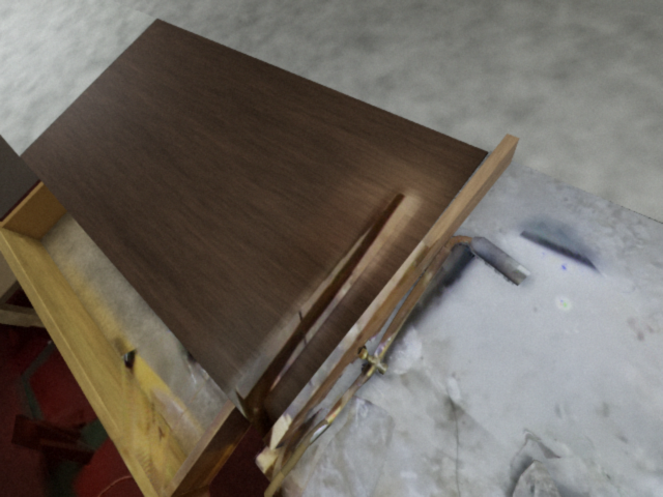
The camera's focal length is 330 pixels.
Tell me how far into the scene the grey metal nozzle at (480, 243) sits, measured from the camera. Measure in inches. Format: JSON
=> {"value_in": 15.4}
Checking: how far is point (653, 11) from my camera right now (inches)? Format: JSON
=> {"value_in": 18.3}
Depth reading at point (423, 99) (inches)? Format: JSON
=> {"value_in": 20.5}
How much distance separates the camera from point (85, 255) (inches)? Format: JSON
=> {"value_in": 30.1}
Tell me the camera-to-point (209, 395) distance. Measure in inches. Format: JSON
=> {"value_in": 22.0}
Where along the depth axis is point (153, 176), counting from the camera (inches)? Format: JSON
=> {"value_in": 24.5}
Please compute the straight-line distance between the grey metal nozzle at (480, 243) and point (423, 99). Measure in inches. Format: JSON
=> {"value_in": 10.3}
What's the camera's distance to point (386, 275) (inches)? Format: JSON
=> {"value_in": 16.9}
